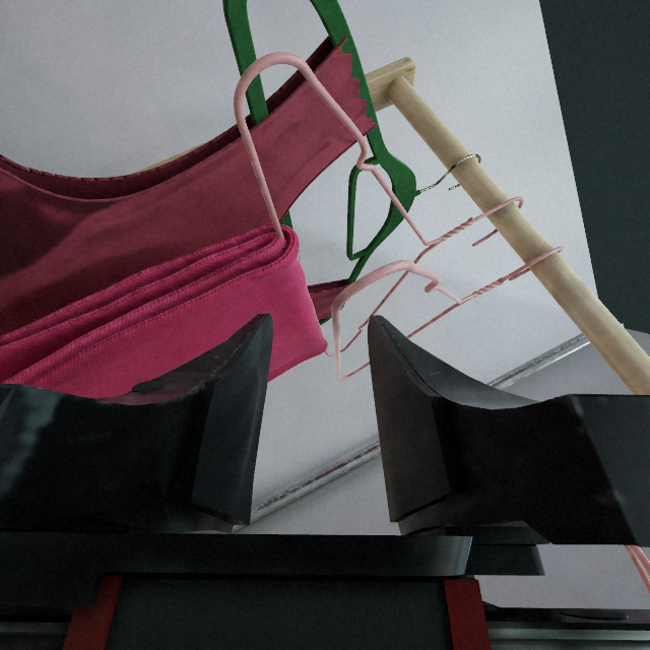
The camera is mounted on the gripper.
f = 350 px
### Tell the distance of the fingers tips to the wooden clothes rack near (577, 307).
The gap is 25.8 centimeters.

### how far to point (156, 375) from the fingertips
About 16.0 centimeters straight-line.

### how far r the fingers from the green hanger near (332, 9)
The fingertips are 14.8 centimeters from the green hanger near (332, 9).

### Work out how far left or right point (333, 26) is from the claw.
Looks like 0.6 centimeters to the right.

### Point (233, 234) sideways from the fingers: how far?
That's 6.8 centimeters to the left.

